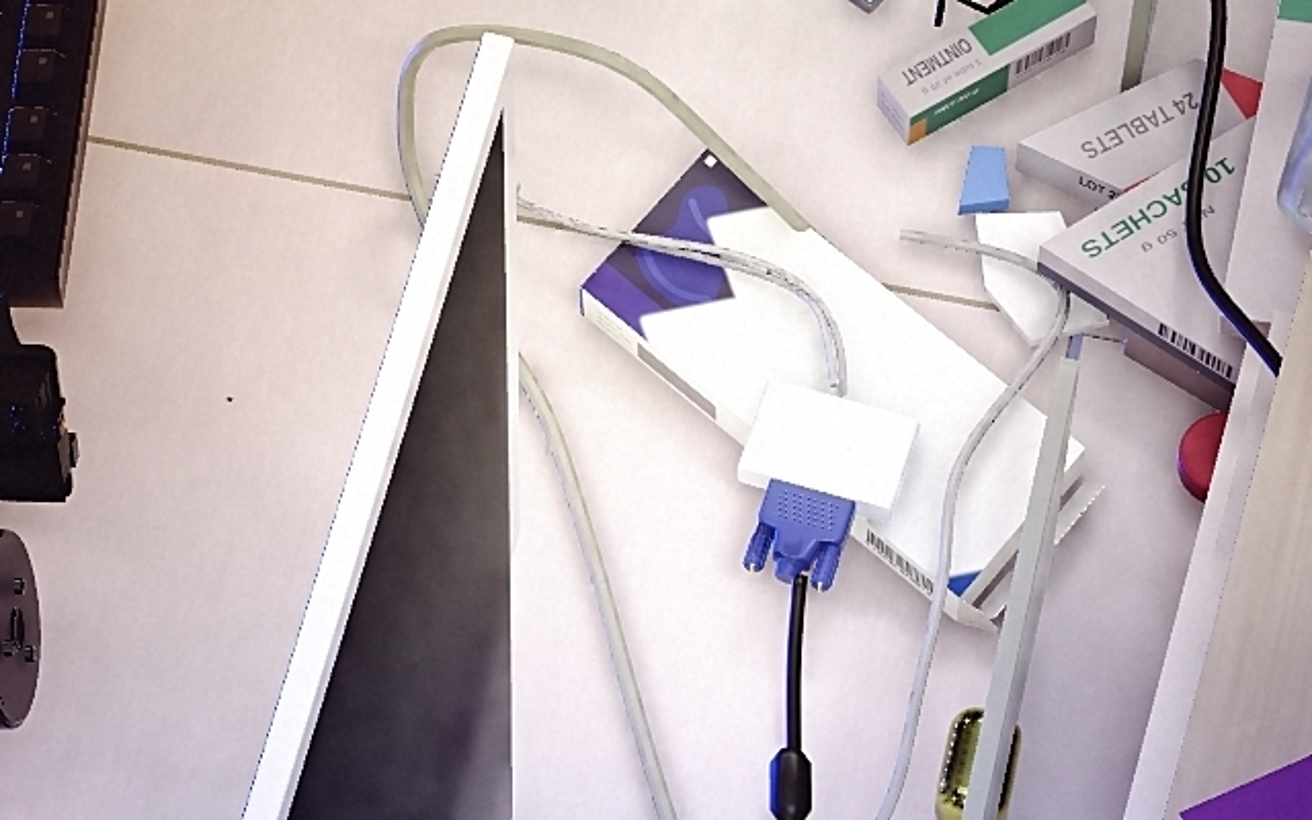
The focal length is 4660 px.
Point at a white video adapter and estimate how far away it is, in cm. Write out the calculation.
Position in the image: (853, 447)
Opposite edges: (789, 584), (843, 400)
Size in pixels = sqrt((843 - 789)**2 + (584 - 400)**2) = 192 px
Physical size ~ 7.2 cm
Distance = focal length * physical size / size in pixels = 4660 * 7.2 / 192 = 174.8 cm
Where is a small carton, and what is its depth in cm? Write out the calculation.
Position in the image: (970, 52)
Opposite edges: (968, 26), (1005, 92)
Size in pixels = sqrt((1005 - 968)**2 + (92 - 26)**2) = 76 px
Physical size ~ 2.9 cm
Distance = focal length * physical size / size in pixels = 4660 * 2.9 / 76 = 177.8 cm
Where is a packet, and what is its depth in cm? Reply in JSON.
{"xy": [1149, 353], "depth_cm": 170.6}
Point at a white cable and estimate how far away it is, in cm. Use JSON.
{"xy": [898, 786], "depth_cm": 152.1}
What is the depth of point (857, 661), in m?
1.664
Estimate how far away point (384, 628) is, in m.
1.182
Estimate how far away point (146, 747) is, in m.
1.652
